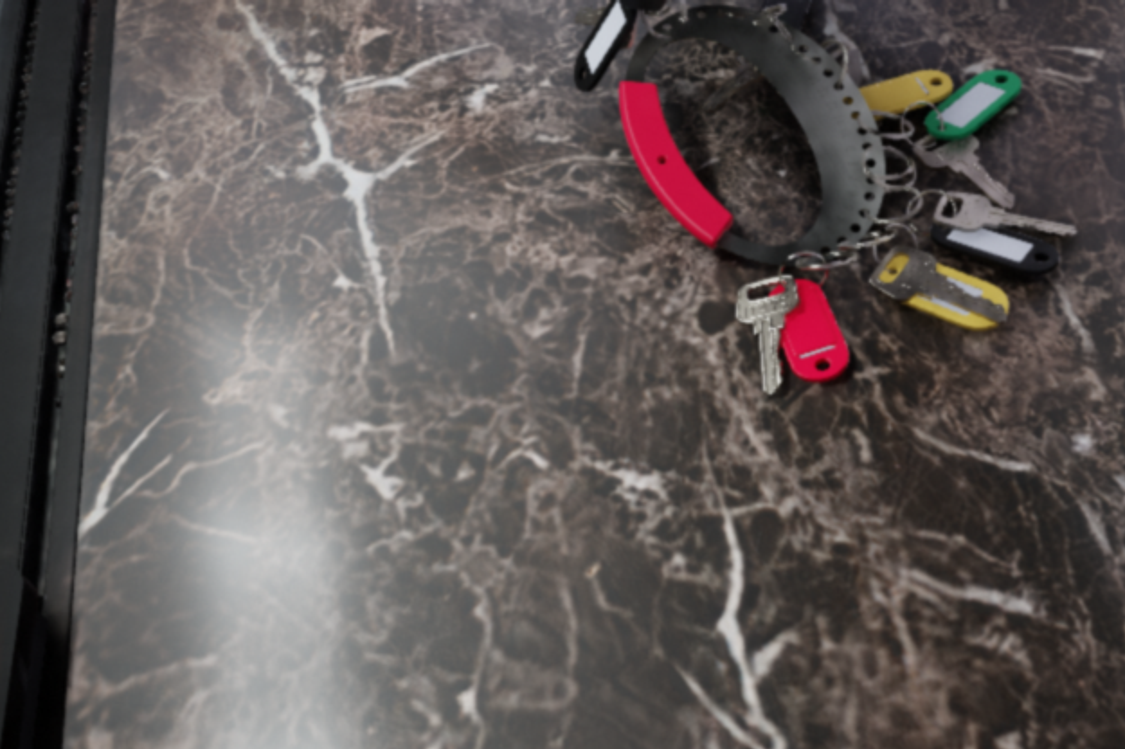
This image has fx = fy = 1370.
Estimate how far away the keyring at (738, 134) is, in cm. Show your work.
Real size ~ 10.1 cm
Edge pixels: (624, 130), (880, 139)
Apparent size = sqrt((880 - 624)**2 + (139 - 130)**2) = 256 px
Distance from the camera = focal length * real size / apparent size = 1370 * 10.1 / 256 = 54.1 cm
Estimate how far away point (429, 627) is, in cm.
44.7
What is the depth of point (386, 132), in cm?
60.4
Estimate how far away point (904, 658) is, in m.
0.42
